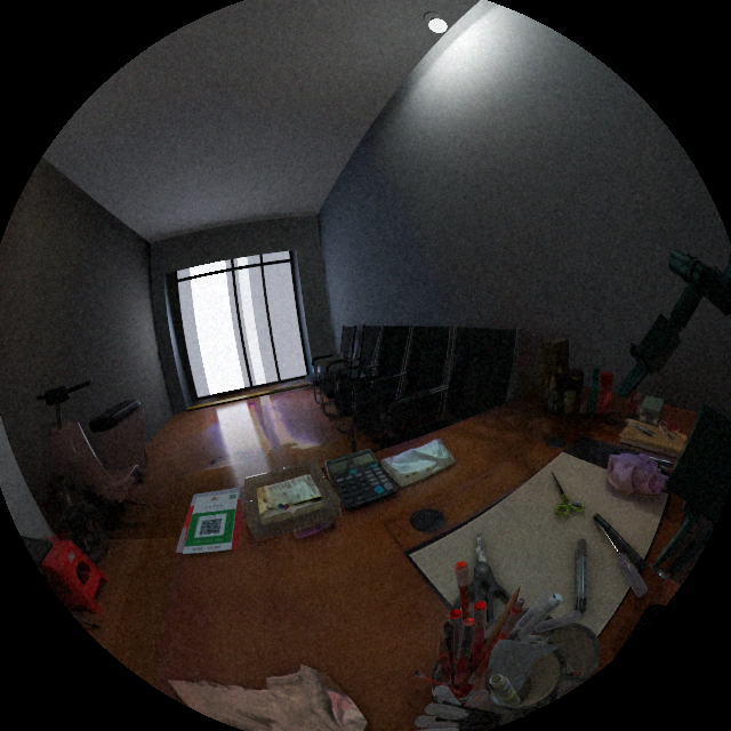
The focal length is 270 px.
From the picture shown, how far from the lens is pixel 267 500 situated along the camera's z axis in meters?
0.491

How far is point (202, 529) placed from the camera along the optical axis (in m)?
0.400

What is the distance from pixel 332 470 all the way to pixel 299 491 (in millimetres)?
91

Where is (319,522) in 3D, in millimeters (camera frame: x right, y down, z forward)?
(-86, 292, 428)

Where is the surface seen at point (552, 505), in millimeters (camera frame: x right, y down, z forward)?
(344, 258, 356)

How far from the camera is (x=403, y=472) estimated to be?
521mm

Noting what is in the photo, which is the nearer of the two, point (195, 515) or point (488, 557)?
point (488, 557)

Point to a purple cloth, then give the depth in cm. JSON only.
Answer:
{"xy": [621, 468], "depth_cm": 30.3}

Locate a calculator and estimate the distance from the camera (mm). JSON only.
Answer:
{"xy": [354, 483], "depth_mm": 523}

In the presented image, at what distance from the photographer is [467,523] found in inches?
15.01

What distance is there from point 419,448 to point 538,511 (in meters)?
0.307

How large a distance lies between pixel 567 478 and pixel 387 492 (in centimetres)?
38.8

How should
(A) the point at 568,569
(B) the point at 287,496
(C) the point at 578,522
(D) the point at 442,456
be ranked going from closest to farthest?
(A) the point at 568,569 → (C) the point at 578,522 → (B) the point at 287,496 → (D) the point at 442,456

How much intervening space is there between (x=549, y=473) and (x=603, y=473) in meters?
0.134

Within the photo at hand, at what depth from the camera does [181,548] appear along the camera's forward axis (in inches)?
13.29

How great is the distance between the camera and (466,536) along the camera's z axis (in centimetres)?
35.4

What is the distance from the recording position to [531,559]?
0.872 feet

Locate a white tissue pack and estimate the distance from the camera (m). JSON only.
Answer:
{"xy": [410, 459], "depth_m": 0.547}

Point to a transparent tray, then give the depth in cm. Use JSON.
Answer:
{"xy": [298, 499], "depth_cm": 49.3}

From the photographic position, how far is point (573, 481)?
391 mm

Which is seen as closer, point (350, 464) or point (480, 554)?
point (480, 554)
